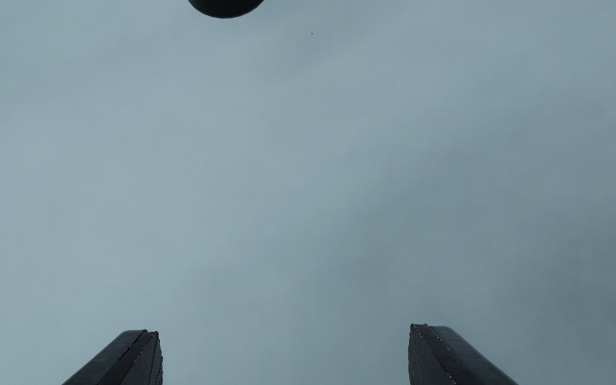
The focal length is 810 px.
farther from lens, pixel (100, 75) or pixel (448, 383): pixel (100, 75)
farther from lens, pixel (42, 335) or pixel (75, 34): pixel (75, 34)
farther from lens, pixel (238, 224) or pixel (467, 360): pixel (238, 224)
pixel (583, 133) camera range: 25.9 centimetres
3D distance between pixel (42, 335) and pixel (467, 360): 16.9 centimetres
